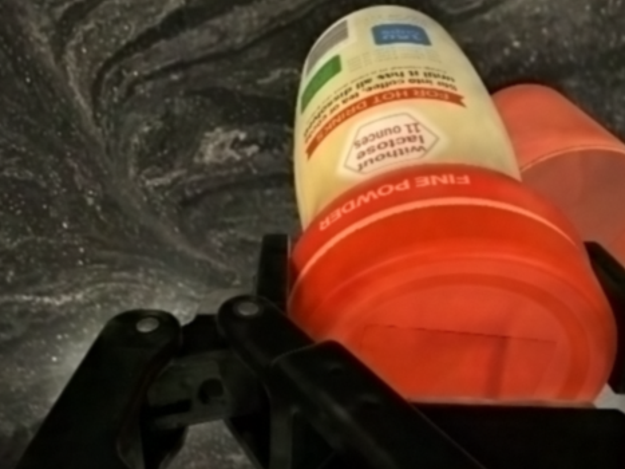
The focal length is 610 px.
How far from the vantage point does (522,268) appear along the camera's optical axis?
11.7 centimetres

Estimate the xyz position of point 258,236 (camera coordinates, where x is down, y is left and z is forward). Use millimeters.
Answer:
(1, 32, 353)

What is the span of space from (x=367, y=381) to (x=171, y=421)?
4.5 cm

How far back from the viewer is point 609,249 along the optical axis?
0.886 ft

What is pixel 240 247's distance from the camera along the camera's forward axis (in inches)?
14.07

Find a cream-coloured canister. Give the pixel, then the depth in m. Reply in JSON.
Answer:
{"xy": [367, 79], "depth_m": 0.188}

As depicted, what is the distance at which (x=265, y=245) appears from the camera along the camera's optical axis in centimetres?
15.0

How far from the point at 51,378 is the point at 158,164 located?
202mm

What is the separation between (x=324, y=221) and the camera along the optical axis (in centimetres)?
13.8

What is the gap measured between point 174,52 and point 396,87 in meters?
0.15

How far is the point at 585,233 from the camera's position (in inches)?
11.16

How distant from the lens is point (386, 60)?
0.20m

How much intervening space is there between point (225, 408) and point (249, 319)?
0.02 m

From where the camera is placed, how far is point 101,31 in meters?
0.28

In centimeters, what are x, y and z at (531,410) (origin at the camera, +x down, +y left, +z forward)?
(2.7, -3.4, 9.6)
